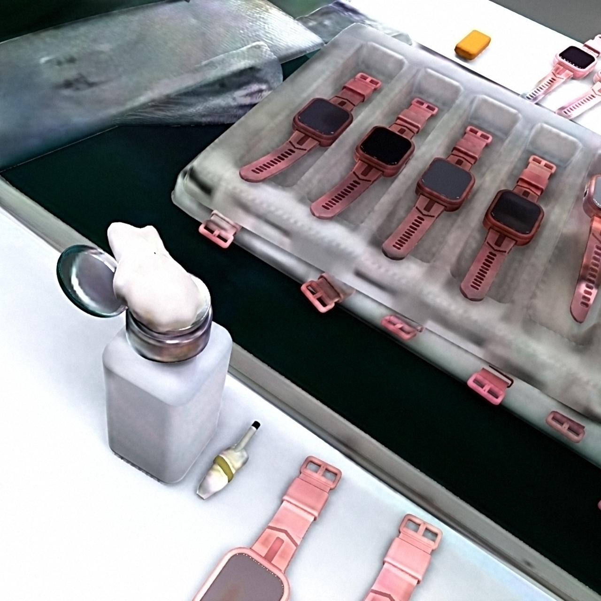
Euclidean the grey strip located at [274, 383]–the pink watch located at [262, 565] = 12.1 cm
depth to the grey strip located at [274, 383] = 46.0 cm
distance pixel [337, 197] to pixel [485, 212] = 12.6 cm
